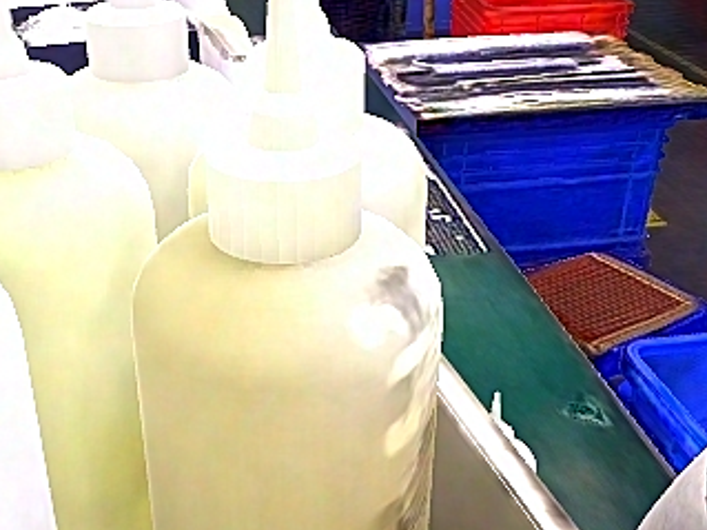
the pale yellow squeeze bottle at (298, 506) depth value (centimeters): 21.3
point (258, 451) ↔ the pale yellow squeeze bottle at (298, 506) distance (centimeters): 1.7
closer one (point (12, 488), point (701, 502)): point (12, 488)
point (94, 457) depth (from camera) (centimeters): 27.8
measured depth of point (652, 307) (centimeters): 186.6
